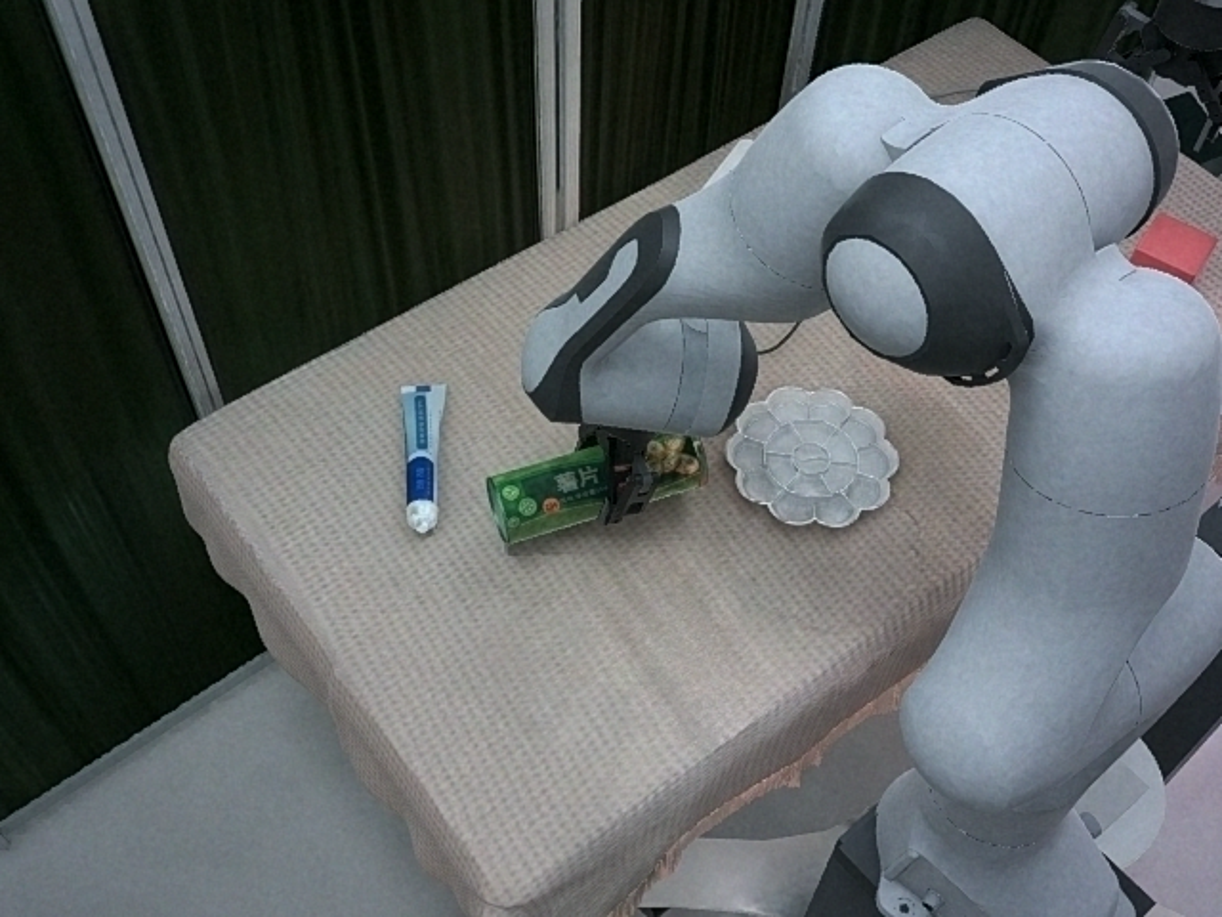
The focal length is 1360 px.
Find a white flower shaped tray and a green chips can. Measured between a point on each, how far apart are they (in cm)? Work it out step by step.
White flower shaped tray: at (821, 480), depth: about 139.6 cm
Green chips can: at (558, 499), depth: about 128.0 cm
Difference in the image plane: about 26.7 cm
Depth difference = 139.6 - 128.0 = 11.6 cm
Straight-line distance = sqrt(difference in the image plane^2 + depth difference^2) = sqrt(26.7^2 + 11.6^2) = 29.1 cm
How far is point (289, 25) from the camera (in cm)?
133.9
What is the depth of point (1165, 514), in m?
0.724
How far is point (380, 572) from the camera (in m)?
1.328
